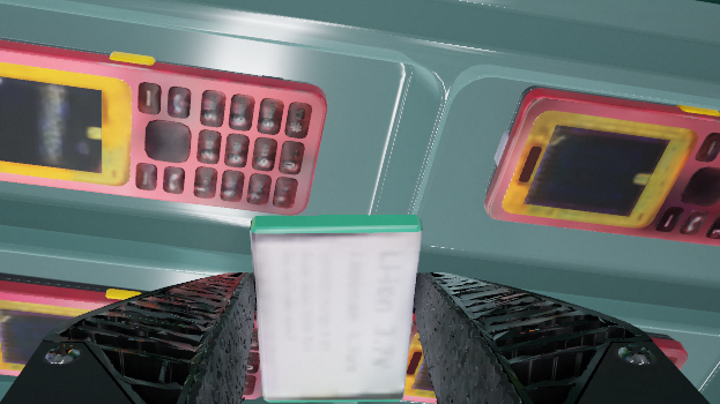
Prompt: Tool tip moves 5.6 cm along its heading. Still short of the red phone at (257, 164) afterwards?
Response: Yep.

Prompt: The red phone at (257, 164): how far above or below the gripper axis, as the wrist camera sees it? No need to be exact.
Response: According to the wrist camera, the red phone at (257, 164) sits relative to the claw's center line at 1 cm up.

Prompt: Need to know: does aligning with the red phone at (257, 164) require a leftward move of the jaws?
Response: Yep.

